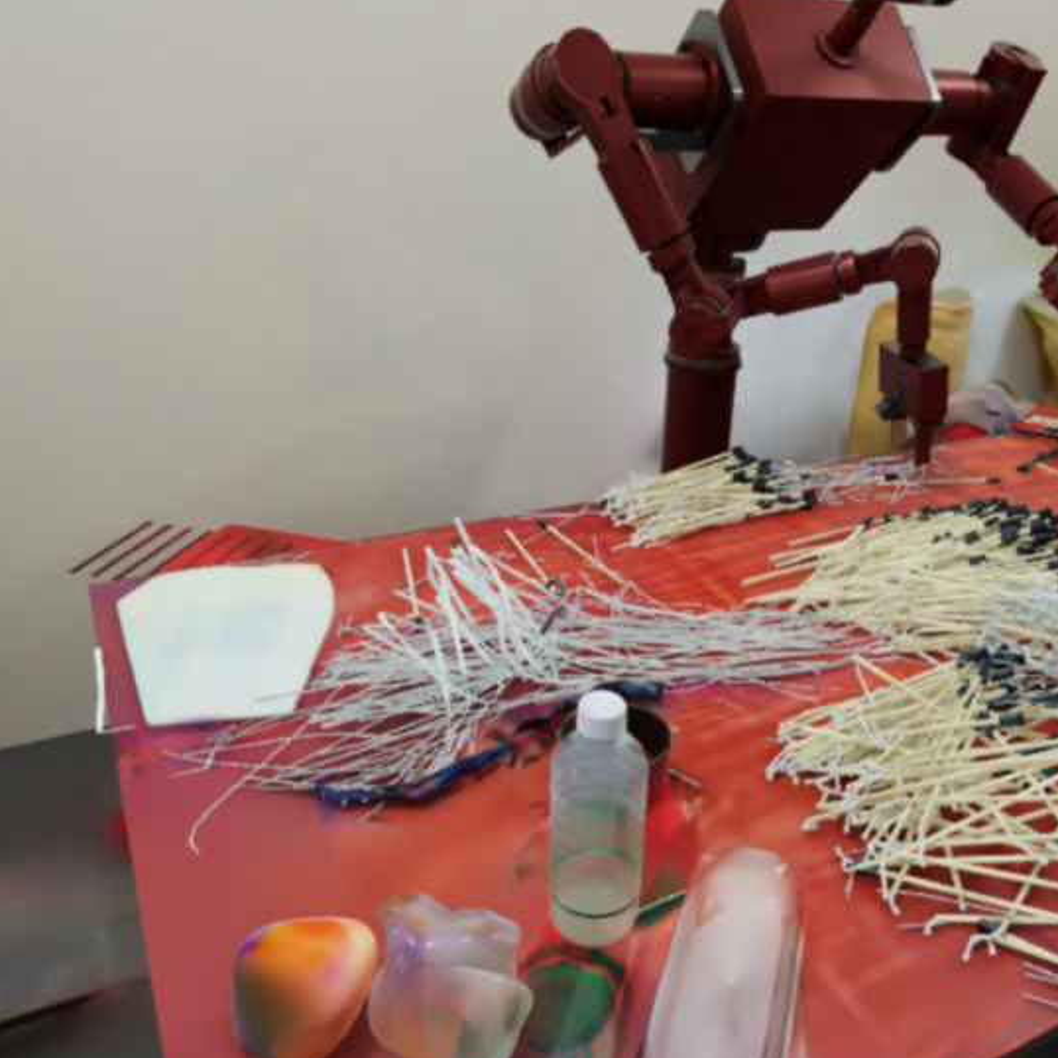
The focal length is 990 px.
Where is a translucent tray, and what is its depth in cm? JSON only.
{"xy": [736, 994], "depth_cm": 69.4}
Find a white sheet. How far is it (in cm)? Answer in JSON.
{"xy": [176, 655], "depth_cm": 99.8}
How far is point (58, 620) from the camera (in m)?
1.800
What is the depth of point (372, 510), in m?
1.991
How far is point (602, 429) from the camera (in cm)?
215.9
